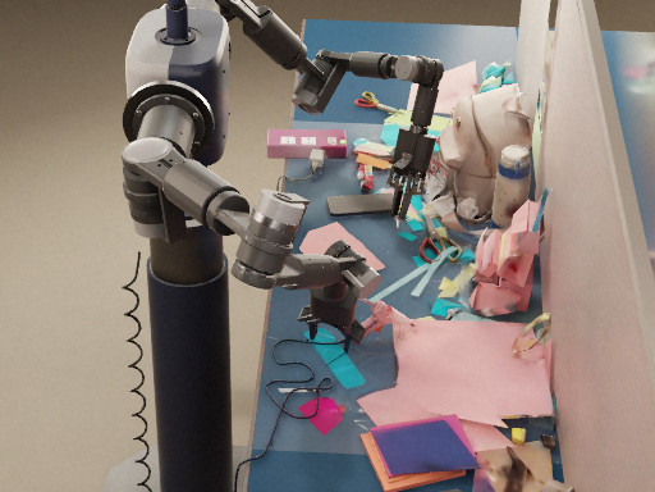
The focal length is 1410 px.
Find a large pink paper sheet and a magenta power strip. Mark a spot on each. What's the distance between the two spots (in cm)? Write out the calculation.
Large pink paper sheet: at (449, 369), depth: about 288.2 cm
Magenta power strip: at (331, 141), depth: about 356.8 cm
Offset across the image: about 56.7 cm
Depth offset = 356.8 - 288.2 = 68.6 cm
Straight-line distance = sqrt(offset across the image^2 + depth offset^2) = sqrt(56.7^2 + 68.6^2) = 89.0 cm
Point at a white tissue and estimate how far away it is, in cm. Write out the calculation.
Pixel: (440, 208)
Opposite edges: (427, 215), (453, 200)
Size in pixels = sqrt((453 - 427)^2 + (215 - 200)^2) = 30 px
Physical size: about 7.3 cm
Depth = focal length * physical size / size in pixels = 1410 * 7.3 / 30 = 343.1 cm
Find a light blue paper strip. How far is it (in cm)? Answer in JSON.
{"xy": [379, 296], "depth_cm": 309.2}
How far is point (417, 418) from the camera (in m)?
2.760
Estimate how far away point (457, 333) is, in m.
2.984
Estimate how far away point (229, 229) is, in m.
2.322
